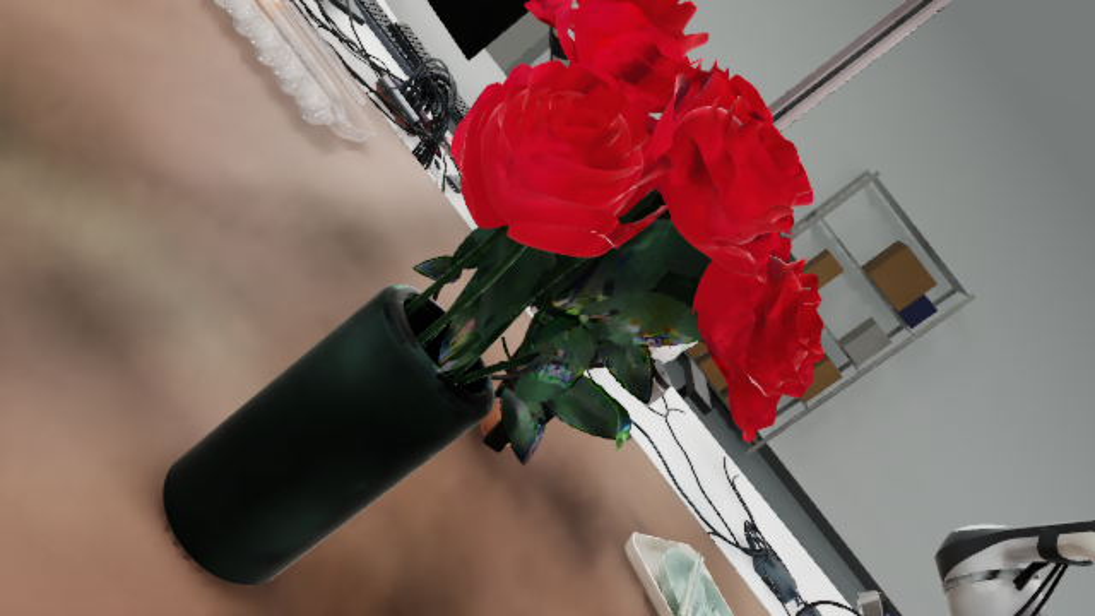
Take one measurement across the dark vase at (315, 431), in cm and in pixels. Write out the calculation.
Actual size ≈ 9.2 cm
Edges: (275, 378), (371, 504)
Size in pixels = sqrt((371 - 275)^2 + (504 - 378)^2) = 158 px
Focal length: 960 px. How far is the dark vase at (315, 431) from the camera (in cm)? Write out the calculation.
Depth = focal length * actual size / size in pixels = 960 * 9.2 / 158 = 55.9 cm
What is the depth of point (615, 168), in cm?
40.9
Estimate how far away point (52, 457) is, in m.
0.52
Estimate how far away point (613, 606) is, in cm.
102.8
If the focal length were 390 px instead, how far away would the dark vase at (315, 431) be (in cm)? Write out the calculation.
Depth = focal length * actual size / size in pixels = 390 * 9.2 / 158 = 22.7 cm
